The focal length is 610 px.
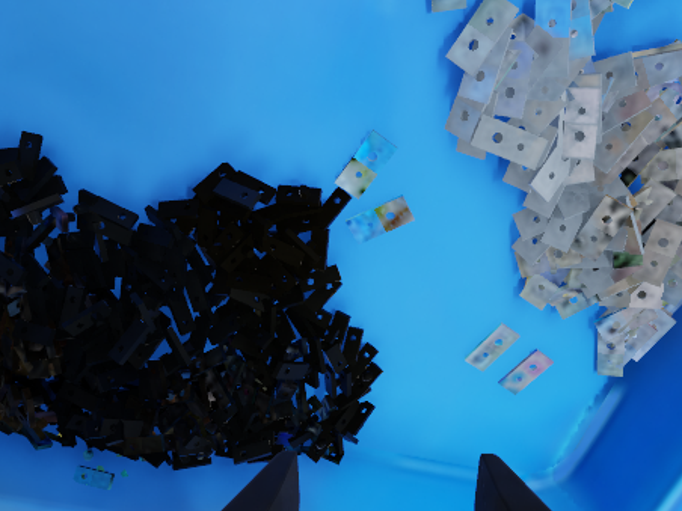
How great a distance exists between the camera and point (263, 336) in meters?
0.150

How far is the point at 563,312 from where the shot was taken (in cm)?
15.1

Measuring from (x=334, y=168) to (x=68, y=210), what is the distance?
6.1cm

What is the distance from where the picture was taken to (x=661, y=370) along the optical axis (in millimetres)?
153

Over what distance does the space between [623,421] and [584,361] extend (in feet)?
0.071

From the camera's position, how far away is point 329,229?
0.466 feet

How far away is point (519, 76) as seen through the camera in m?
0.124

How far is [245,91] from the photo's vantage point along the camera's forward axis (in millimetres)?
132

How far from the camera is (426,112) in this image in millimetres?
132

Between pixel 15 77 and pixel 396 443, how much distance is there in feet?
0.429

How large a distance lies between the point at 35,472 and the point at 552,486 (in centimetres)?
14.4

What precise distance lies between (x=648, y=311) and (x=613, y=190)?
0.037m

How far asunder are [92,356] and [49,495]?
4.1cm

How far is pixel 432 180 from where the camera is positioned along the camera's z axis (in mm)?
139

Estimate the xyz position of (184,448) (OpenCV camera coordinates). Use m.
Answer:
(-0.039, 0.049, 0.154)

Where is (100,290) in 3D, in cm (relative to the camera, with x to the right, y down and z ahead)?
(-5.8, 0.9, 15.4)

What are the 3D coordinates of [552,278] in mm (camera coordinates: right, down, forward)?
(52, 6, 145)

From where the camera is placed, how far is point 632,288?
0.473 feet
